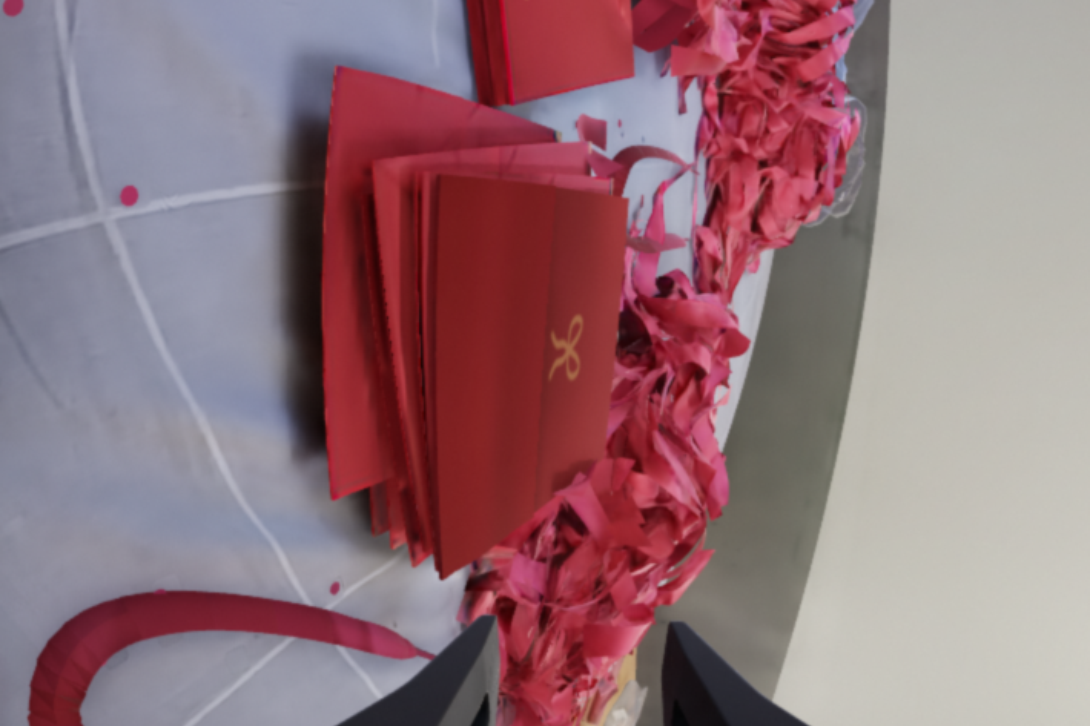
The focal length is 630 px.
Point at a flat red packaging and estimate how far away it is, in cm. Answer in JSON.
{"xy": [502, 361], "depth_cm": 22.3}
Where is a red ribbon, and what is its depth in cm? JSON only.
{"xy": [66, 663], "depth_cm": 12.0}
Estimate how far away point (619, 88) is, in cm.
36.2
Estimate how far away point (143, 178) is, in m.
0.12
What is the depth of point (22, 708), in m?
0.11
